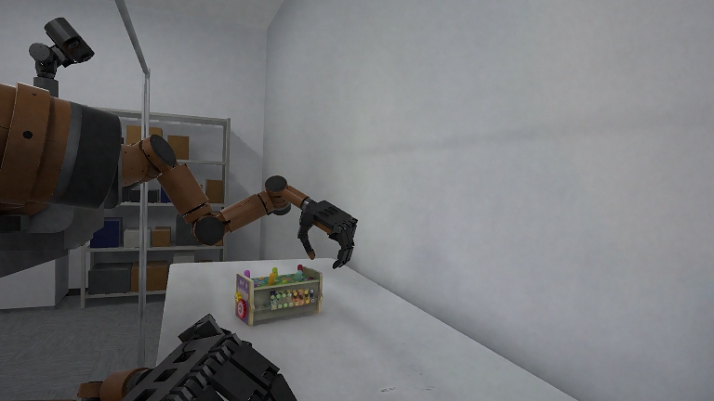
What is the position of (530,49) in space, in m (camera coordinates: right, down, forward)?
(0.449, -0.392, 1.067)

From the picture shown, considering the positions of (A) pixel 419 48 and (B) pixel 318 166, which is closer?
(A) pixel 419 48

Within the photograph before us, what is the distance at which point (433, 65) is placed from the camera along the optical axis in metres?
1.482

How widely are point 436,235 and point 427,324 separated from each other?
12.38 inches

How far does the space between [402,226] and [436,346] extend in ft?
2.060

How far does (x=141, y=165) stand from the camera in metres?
1.278

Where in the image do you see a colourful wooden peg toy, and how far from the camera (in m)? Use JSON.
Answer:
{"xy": [265, 291], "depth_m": 1.219}

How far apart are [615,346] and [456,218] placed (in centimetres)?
58.8

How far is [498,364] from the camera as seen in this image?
1021 millimetres

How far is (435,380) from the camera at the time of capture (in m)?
0.925

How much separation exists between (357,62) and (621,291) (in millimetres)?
1675

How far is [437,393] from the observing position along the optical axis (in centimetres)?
86.8

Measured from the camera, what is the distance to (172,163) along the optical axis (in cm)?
138.9

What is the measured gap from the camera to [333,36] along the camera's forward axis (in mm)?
2501

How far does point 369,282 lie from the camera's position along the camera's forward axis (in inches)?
69.85

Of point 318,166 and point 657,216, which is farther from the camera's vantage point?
point 318,166

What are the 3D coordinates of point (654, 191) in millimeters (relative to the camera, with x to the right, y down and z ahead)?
(563, -17, 779)

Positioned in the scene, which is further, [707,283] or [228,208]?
[228,208]
